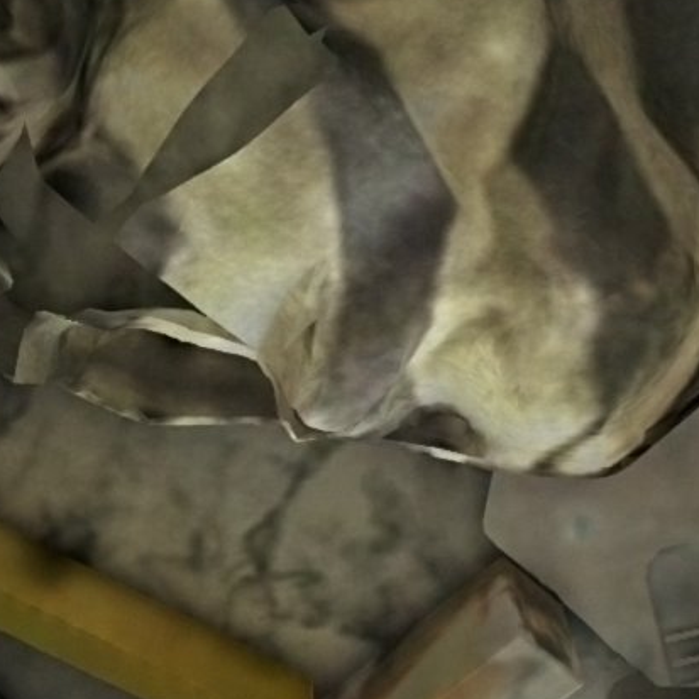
### what depth is the wooden block near x=510, y=645 at
Tell me briefly.
Estimated at 295 mm.

### what is distance of the point at x=80, y=124 to the camera
Tell me briefly.
It's 198 mm away.

### what depth is the point at x=515, y=627 at
Tell me briefly.
Roughly 296 mm from the viewpoint.

### How far away from the viewer does the point at x=478, y=115 sit? Tell me briefly.
I'd say 192 mm.

### which is nearer, the point at x=672, y=259 or the point at x=511, y=693
Tell me briefly.
The point at x=672, y=259 is closer.

